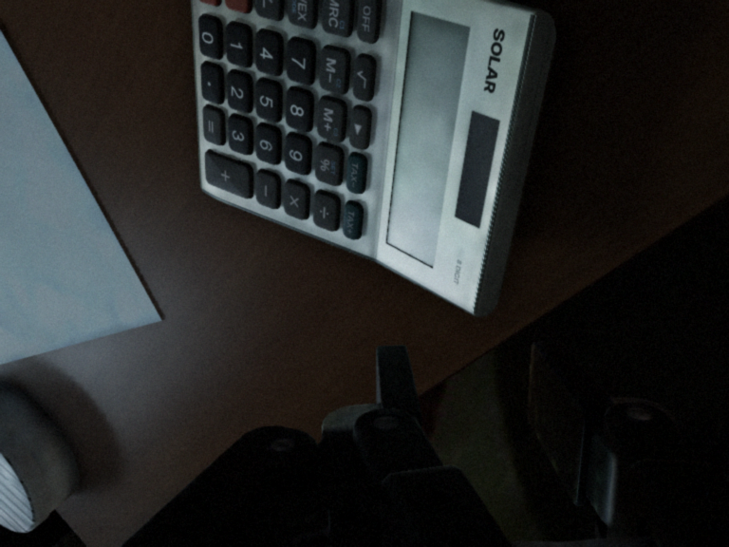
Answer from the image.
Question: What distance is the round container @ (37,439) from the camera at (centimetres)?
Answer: That's 47.9 cm.

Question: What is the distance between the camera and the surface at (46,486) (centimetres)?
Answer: Approximately 48.0 cm.

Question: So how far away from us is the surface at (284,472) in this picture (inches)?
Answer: I'd estimate 4.3 in.

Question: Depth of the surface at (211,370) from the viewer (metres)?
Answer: I'd estimate 0.371 m.

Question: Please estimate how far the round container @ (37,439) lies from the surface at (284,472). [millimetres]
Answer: That's roughly 434 mm.

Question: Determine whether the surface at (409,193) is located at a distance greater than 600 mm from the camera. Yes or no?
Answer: No

